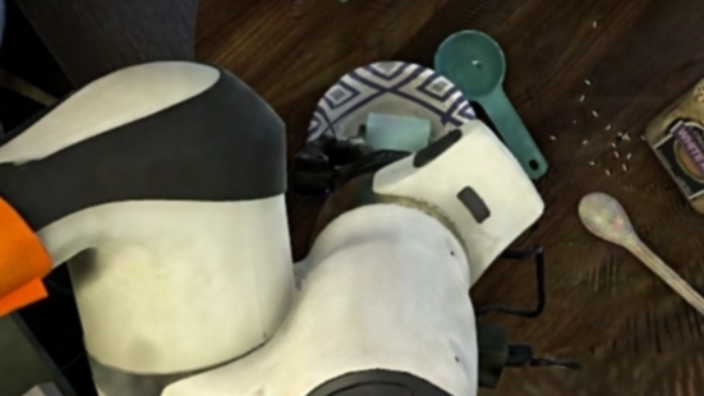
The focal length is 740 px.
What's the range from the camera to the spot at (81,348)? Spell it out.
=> One thousand five hundred ninety-one millimetres
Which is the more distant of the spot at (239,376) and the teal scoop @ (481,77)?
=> The teal scoop @ (481,77)
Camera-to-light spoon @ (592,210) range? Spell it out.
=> Six hundred thirty-eight millimetres
